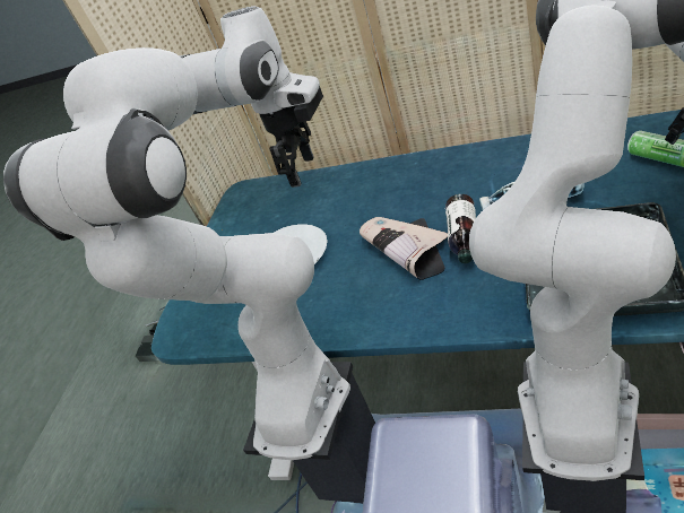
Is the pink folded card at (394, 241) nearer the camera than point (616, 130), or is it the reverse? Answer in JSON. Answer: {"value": "point (616, 130)"}
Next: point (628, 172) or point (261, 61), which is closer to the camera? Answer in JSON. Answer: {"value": "point (261, 61)"}
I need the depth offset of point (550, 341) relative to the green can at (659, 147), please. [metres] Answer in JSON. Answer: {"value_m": -0.5}
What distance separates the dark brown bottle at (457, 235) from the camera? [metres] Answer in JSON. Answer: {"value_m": 1.3}
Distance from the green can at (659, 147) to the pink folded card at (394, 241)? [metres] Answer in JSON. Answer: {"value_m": 0.6}
